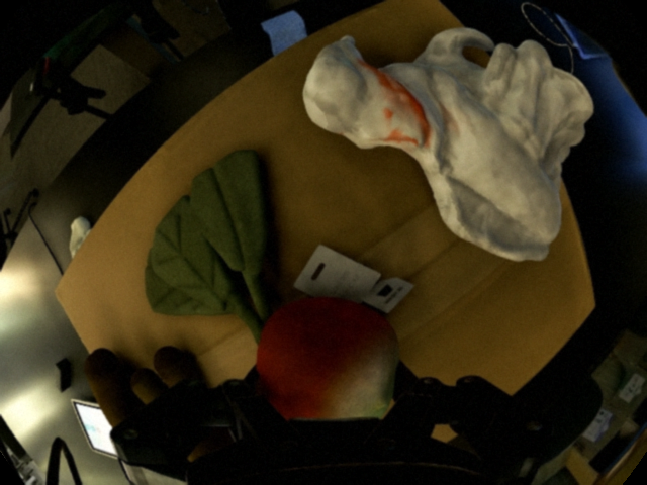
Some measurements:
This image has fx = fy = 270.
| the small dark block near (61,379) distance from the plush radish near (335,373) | 91.5 cm |
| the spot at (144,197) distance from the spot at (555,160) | 27.5 cm |
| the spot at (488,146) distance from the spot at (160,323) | 24.4 cm |
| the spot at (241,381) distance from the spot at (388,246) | 11.6 cm |
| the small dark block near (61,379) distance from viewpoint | 43.0 cm |
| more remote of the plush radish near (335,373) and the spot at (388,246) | The spot at (388,246) |
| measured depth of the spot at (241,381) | 10.6 cm |
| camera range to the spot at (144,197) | 16.4 cm |
